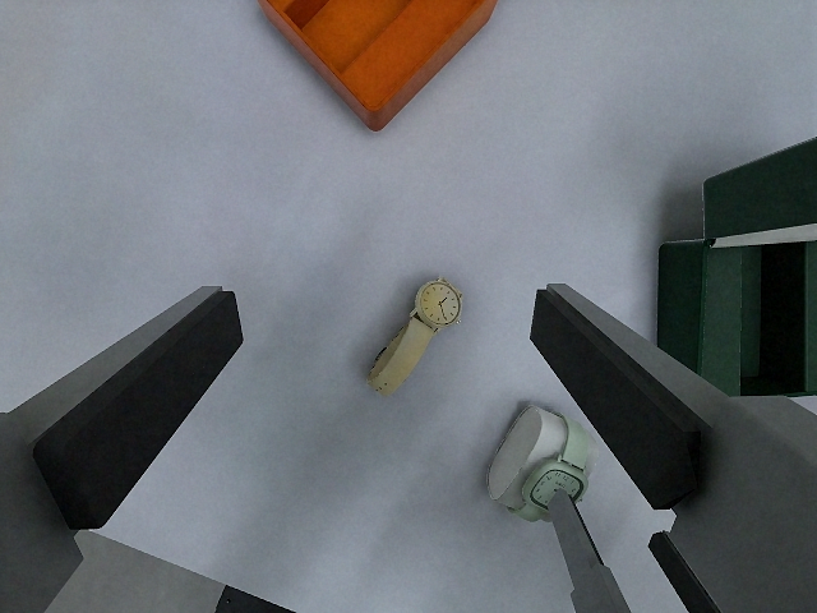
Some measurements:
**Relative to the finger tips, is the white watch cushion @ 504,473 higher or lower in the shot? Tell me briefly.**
The white watch cushion @ 504,473 is lower in the shot.

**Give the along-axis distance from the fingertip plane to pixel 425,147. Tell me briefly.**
7.8 inches along the approach axis.

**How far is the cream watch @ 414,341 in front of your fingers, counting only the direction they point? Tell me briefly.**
5.0 inches from the fingertips.

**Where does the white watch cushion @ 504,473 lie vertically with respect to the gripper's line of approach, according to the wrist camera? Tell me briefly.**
It's 6.8 inches down.

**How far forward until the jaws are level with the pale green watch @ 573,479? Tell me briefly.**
3.6 inches in the pointing direction.

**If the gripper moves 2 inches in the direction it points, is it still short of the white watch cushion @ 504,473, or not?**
yes

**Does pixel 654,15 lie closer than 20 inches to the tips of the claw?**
yes

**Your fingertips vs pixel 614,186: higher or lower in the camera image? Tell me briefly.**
The fingertips are lower in the camera image.

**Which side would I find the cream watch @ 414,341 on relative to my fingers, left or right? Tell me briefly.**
For the cream watch @ 414,341, it's right.

